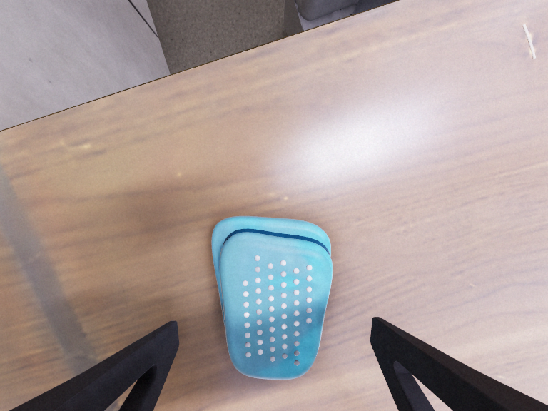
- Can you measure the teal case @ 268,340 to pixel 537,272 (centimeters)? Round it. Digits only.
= 17
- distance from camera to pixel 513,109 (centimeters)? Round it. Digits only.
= 10
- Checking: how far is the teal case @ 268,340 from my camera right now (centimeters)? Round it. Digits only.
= 9
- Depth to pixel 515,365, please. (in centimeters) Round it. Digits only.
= 11
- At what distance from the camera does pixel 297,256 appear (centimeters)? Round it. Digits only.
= 8
